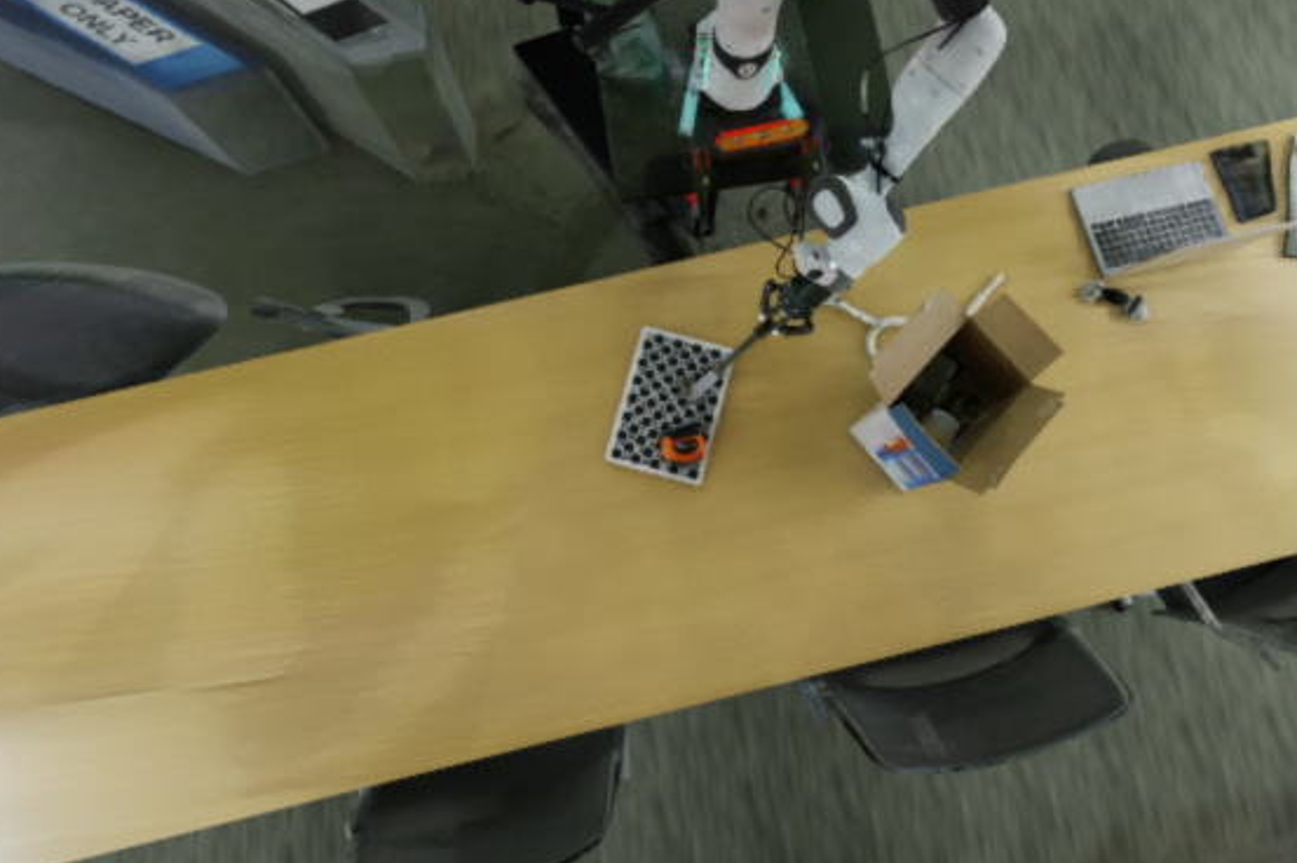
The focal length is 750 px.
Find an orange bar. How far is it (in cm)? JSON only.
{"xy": [754, 141], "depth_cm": 154.5}
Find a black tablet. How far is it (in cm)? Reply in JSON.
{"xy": [1255, 191], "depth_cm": 168.1}
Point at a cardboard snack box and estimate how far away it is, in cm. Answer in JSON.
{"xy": [1012, 411], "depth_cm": 133.6}
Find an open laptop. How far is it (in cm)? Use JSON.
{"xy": [1176, 198], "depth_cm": 167.2}
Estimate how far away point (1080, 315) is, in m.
1.628
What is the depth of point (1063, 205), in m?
1.676
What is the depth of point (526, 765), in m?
1.626
